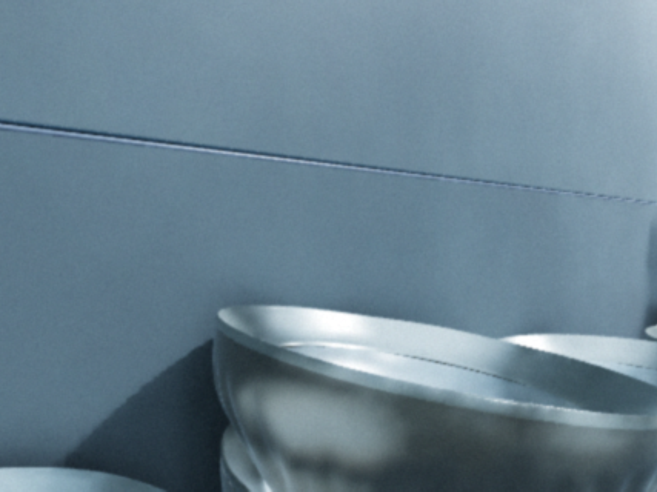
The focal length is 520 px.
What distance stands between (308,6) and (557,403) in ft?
0.53

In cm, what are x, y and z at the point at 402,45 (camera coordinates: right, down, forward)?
(3.2, -8.8, 23.0)

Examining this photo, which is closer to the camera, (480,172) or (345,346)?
(345,346)

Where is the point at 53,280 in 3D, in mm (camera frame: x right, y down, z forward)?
(-72, 9, 136)

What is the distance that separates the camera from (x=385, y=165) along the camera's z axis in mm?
220

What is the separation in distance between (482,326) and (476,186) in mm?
70

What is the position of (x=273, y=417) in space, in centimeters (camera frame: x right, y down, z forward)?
(-1.1, 3.3, 10.0)

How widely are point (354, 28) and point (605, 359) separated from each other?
0.21 m

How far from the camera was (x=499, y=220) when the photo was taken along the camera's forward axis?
276mm

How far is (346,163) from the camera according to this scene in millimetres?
205

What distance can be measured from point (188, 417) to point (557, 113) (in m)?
0.28

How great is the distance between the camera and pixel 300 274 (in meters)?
0.19

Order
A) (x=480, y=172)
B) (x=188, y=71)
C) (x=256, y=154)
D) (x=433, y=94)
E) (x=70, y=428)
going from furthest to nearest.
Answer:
(x=480, y=172) → (x=433, y=94) → (x=256, y=154) → (x=188, y=71) → (x=70, y=428)

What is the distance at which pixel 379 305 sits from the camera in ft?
0.71

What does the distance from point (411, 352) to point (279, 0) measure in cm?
13.5

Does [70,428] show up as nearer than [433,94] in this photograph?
Yes

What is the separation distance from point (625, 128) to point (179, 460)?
38.7 cm

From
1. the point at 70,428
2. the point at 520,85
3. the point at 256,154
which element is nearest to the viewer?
the point at 70,428

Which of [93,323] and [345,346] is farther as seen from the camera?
[345,346]

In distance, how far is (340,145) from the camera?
0.20 m

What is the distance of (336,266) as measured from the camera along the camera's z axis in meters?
0.20

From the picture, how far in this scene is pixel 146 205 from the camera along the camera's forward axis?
0.15 m

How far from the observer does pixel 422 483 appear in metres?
0.09
